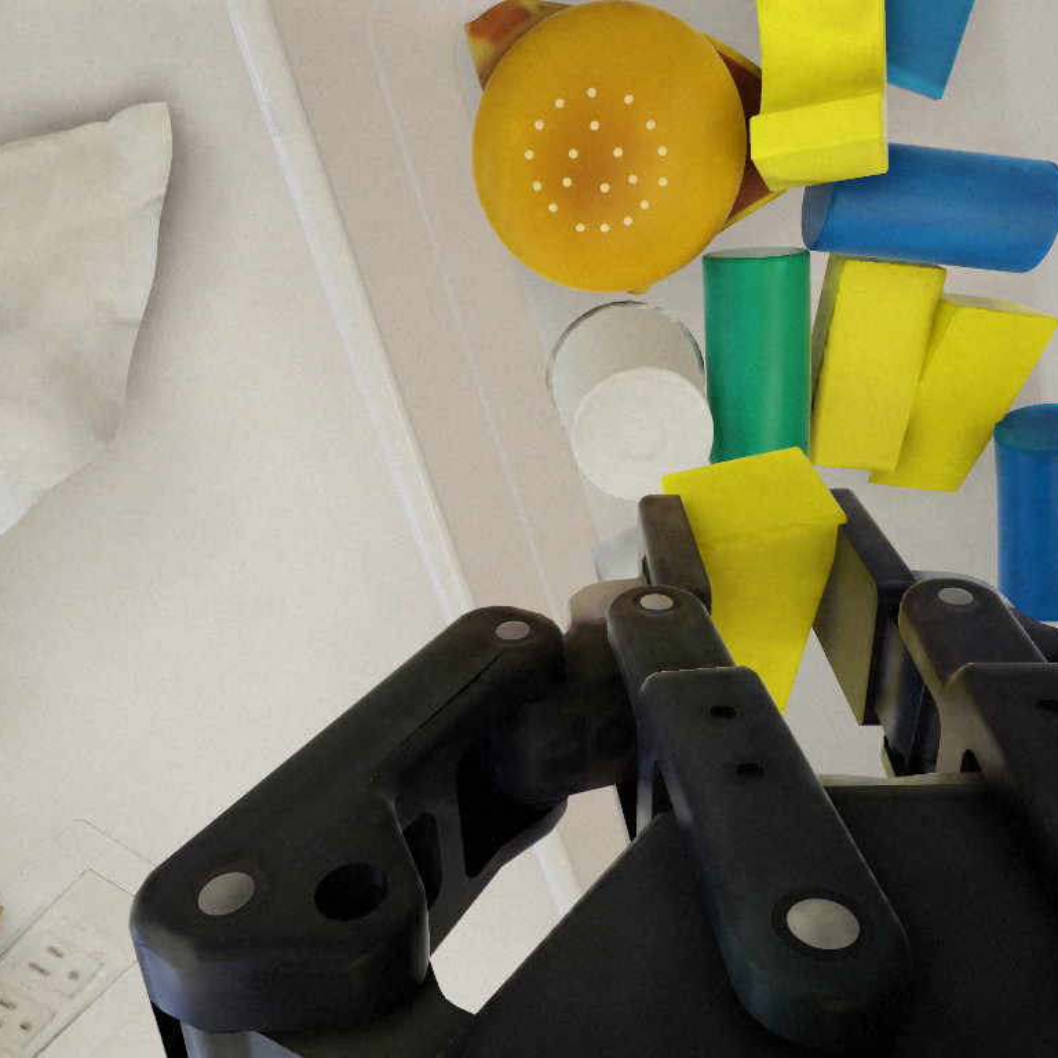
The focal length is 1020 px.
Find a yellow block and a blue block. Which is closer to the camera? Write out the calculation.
Yellow block: at (830, 94), depth ≈ 24.9 cm
Blue block: at (1053, 543), depth ≈ 29.7 cm
Comparison: 24.9 < 29.7
Closer to the camera: yellow block
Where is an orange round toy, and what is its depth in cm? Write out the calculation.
Pixel: (630, 106)
Edges: (471, 146), (746, 146)
Size in pixels = 746 − 471 = 275 px
Physical size ≈ 7.1 cm
Depth = focal length × physical size ÷ size in pixels = 1020 × 7.1 ÷ 275 = 26.3 cm
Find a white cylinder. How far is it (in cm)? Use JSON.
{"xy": [663, 409], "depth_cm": 26.4}
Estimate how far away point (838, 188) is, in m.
0.263
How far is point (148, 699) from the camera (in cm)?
36.4
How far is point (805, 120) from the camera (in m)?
0.236
